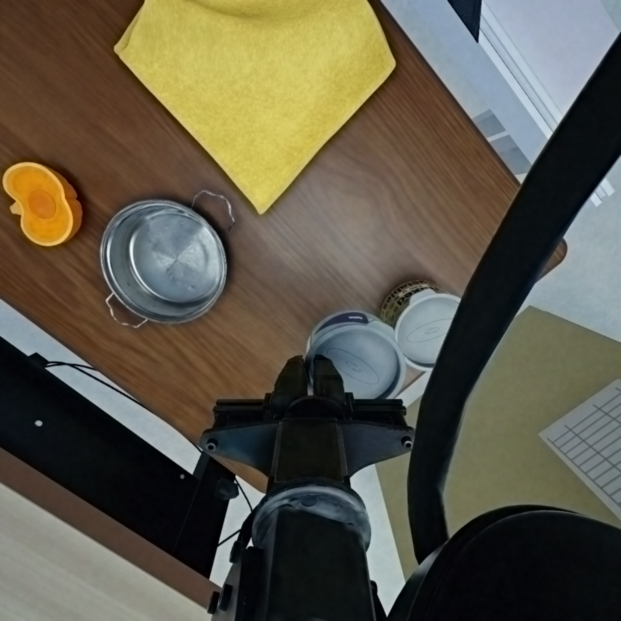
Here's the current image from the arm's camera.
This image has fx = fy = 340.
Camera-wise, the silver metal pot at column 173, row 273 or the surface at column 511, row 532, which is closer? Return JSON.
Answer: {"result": "surface at column 511, row 532"}
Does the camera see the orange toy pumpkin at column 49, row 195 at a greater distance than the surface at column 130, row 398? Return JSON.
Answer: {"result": false}
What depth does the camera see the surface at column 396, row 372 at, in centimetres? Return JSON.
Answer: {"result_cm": 22.1}
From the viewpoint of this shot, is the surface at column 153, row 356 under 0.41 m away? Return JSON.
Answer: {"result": true}
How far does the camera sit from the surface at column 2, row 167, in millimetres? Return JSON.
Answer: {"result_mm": 270}
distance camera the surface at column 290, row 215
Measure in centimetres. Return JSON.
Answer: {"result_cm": 28.5}
